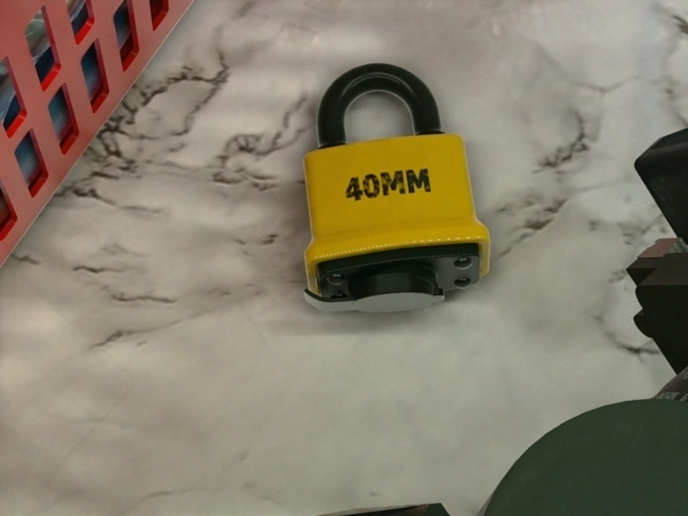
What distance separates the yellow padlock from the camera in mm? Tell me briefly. Somewhere near 551 mm.
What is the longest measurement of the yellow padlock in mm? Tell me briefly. About 70 mm, I think.
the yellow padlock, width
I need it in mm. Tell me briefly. Around 44 mm across.
